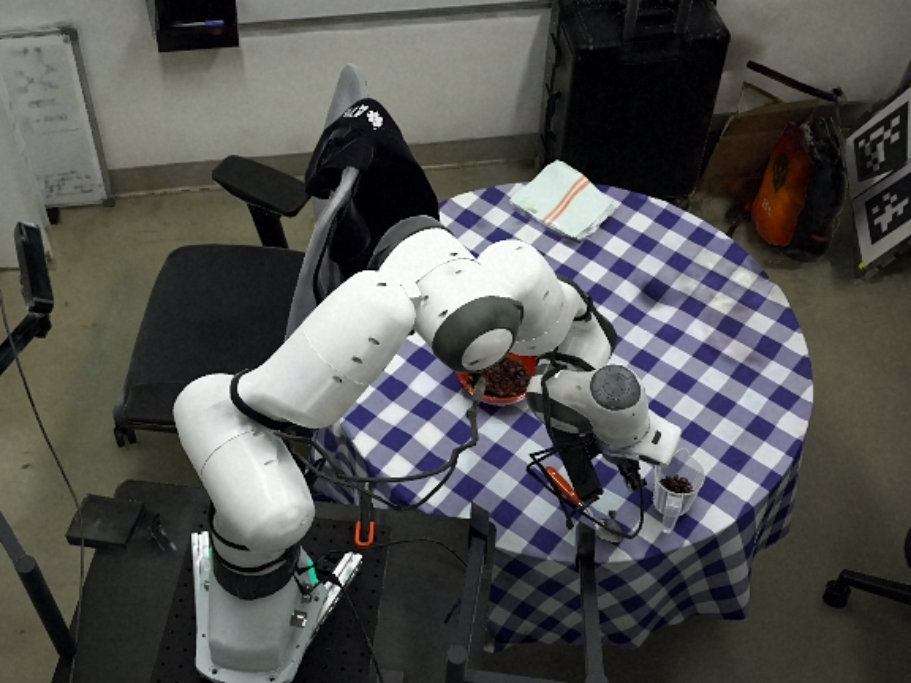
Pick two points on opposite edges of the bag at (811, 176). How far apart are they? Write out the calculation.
Actual size: about 36.6 cm
Edges: (775, 244), (839, 126)
Size in the image = sqrt((839 - 775)^2 + (244 - 126)^2) = 134 px
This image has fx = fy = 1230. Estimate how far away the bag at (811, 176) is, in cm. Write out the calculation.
Depth = focal length * actual size / size in the image = 1230 * 36.6 / 134 = 336.0 cm
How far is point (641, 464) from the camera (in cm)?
216.9
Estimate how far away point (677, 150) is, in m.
3.409
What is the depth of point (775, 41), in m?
3.554
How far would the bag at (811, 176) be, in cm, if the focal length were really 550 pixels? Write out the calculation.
Depth = focal length * actual size / size in the image = 550 * 36.6 / 134 = 150.2 cm
